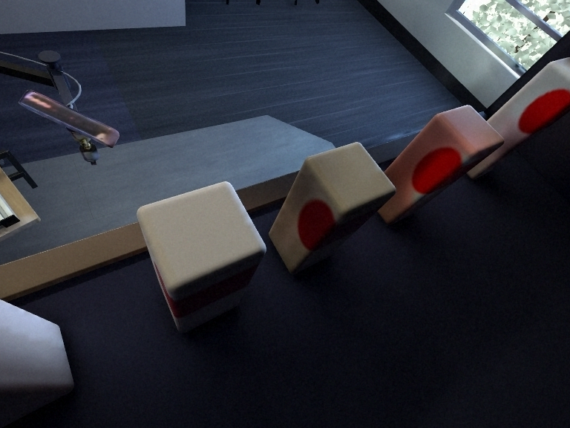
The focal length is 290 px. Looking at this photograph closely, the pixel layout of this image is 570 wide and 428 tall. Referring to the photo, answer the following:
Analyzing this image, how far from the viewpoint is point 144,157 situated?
6.408ft

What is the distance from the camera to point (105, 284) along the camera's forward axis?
164mm

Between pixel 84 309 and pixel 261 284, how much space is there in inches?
3.85

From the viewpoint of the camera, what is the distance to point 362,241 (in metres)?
0.225

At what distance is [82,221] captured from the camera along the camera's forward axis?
1.640 m

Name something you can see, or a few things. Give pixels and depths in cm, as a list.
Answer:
- carton [462, 150]: 16.8 cm

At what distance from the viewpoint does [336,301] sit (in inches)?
7.69

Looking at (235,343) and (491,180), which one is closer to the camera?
(235,343)

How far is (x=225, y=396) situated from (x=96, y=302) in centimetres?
8.6

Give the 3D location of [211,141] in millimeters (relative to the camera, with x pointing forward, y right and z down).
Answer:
(2169, -542, -537)

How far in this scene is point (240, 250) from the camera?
0.333 feet

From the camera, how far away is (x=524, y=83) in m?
0.320

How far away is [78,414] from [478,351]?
24.0 cm

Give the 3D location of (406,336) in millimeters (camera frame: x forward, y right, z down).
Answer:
(196, 81, 82)

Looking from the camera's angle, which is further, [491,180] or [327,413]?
[491,180]

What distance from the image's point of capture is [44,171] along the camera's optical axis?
1729 mm

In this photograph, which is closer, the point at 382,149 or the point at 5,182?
the point at 382,149

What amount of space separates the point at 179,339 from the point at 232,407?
0.045 metres
